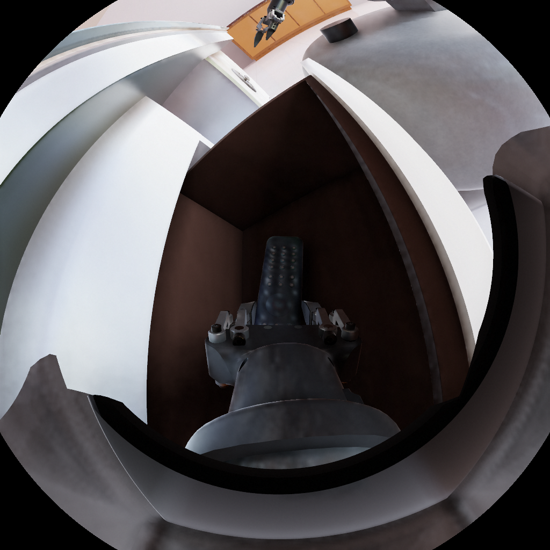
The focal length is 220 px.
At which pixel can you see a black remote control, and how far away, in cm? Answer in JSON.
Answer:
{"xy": [276, 280], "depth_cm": 23.9}

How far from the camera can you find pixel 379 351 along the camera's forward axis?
192mm

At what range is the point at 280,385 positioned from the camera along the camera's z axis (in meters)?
0.063

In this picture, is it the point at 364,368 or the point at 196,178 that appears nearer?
the point at 364,368

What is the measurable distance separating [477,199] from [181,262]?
0.480 metres

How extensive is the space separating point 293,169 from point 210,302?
0.721 ft

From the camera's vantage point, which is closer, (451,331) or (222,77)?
(451,331)

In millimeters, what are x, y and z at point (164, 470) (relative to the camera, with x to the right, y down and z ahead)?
(-8, 14, 10)

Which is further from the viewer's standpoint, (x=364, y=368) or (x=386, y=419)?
(x=364, y=368)

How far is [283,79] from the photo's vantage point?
38.71 inches

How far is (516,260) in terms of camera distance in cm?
0.9

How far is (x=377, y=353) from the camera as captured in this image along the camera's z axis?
192 mm

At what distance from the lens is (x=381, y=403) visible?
0.557 ft

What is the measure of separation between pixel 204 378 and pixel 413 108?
1.295ft

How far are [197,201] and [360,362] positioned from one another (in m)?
0.323

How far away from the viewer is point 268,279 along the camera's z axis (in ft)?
0.788

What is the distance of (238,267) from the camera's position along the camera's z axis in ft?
1.193

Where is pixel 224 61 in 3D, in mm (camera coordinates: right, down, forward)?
(-158, -670, 438)
